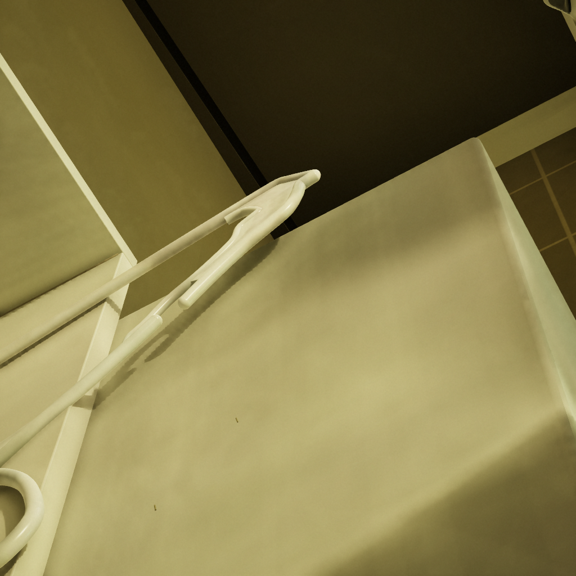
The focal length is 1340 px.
From where the picture was taken, the spot at pixel 160,75 is about 108.2 inches away.
The spot at pixel 243,212 sits 27.6 inches from the camera.
In the depth comparison of the spot at pixel 381,300 and the spot at pixel 397,39, the closer one is the spot at pixel 381,300.
Comparing the spot at pixel 525,46 with the spot at pixel 128,475, the nearer to the camera is the spot at pixel 128,475.
The spot at pixel 231,355 is at a depth of 23.4 inches.
